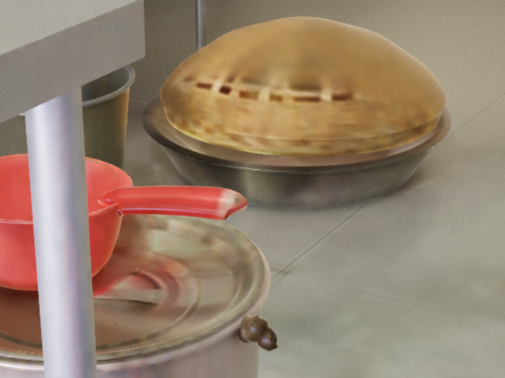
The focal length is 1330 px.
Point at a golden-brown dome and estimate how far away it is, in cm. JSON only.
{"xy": [289, 106], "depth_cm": 240.9}
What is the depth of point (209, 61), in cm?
255.3
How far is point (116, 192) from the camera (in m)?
1.21
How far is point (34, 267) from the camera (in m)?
1.20
